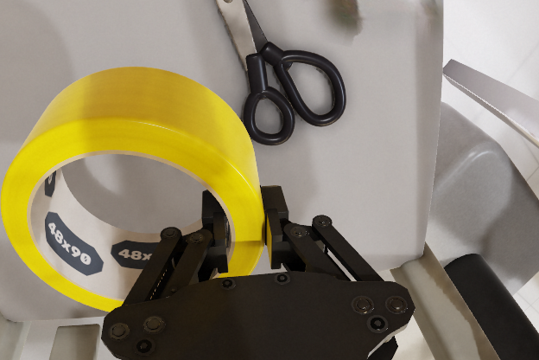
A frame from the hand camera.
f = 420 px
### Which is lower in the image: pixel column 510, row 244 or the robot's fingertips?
pixel column 510, row 244

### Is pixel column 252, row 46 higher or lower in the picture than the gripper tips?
higher

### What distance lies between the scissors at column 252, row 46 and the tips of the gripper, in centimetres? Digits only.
12.8

